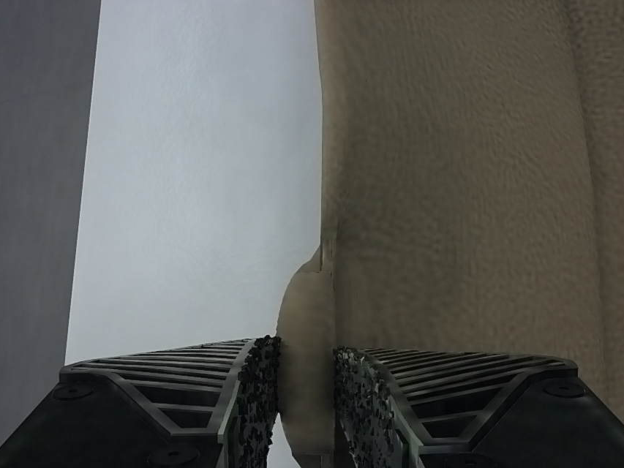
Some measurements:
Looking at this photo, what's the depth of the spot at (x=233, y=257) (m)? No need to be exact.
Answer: 0.34
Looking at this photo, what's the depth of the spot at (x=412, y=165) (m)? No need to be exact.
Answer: 0.17
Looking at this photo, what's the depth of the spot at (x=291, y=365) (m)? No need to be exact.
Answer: 0.14
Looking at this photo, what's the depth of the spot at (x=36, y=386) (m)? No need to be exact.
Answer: 1.51
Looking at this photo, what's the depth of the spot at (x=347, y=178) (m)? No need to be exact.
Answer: 0.16
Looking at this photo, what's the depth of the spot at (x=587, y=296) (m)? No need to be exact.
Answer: 0.21
